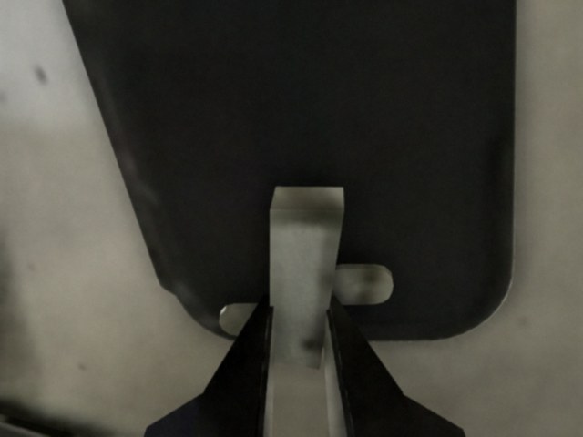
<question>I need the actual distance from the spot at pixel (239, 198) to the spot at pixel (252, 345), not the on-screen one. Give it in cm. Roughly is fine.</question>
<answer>4 centimeters.</answer>
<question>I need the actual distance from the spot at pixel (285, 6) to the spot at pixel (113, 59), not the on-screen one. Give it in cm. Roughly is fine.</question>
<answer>3 centimeters.</answer>
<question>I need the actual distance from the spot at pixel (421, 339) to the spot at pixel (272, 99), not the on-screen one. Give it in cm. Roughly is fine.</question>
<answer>6 centimeters.</answer>
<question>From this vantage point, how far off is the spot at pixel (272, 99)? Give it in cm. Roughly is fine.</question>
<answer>8 centimeters.</answer>
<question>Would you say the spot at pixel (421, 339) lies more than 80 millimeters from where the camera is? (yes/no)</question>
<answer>Yes.</answer>
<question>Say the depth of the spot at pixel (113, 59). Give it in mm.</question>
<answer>86 millimeters.</answer>
